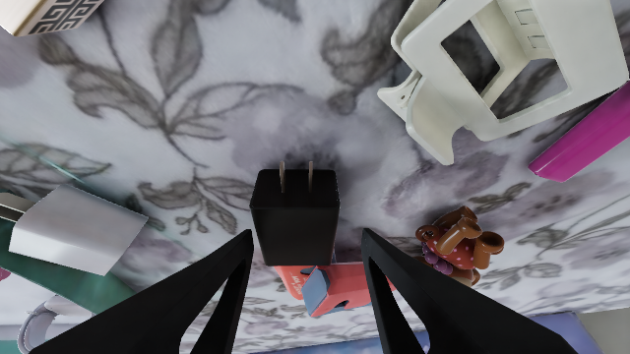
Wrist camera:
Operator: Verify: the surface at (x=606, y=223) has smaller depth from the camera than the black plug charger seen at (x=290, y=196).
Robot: no
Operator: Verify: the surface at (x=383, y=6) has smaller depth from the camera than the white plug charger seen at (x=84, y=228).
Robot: yes
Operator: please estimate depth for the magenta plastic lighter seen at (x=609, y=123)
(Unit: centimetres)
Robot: 8.9
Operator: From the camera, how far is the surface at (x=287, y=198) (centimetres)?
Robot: 9.7
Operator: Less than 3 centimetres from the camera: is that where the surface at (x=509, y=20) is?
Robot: no
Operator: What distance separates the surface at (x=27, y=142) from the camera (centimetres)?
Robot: 10.2
